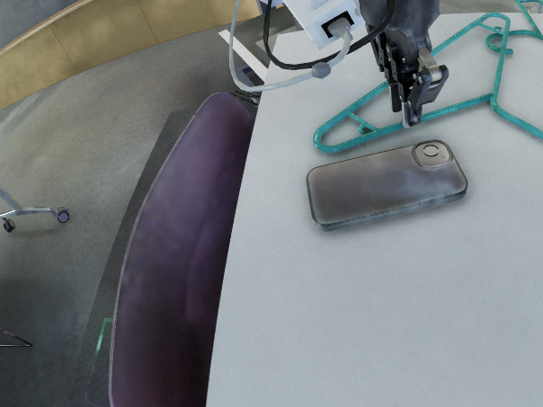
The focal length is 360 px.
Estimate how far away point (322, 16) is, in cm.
20.3
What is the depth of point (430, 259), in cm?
29.4
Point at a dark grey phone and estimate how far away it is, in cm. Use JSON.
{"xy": [396, 177], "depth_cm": 34.2}
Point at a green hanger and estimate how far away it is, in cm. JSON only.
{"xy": [477, 100], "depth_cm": 39.5}
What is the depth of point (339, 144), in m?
0.388
